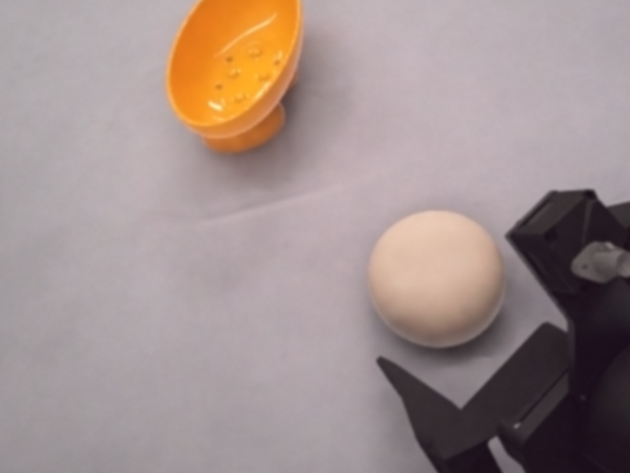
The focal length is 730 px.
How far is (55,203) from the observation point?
1.537 ft

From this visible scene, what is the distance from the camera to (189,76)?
454 millimetres

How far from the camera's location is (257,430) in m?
0.378

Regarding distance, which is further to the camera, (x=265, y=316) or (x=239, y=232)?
(x=239, y=232)

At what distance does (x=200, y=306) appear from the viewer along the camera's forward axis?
0.416 metres

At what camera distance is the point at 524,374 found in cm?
28.4

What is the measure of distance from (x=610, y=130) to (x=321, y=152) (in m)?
0.172

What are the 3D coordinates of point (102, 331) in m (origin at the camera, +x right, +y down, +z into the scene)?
(-0.118, 0.052, 0.419)

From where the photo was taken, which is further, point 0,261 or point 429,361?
point 0,261

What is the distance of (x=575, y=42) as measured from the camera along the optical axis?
45.9cm

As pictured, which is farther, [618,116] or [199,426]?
[618,116]

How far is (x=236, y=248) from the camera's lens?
16.92 inches

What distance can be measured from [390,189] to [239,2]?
0.165m

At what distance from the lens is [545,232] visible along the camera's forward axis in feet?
0.746

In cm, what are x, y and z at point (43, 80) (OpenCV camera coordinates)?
(-19.3, -11.1, 52.4)

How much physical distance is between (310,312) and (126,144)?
0.177 m

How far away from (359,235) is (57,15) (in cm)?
30.9
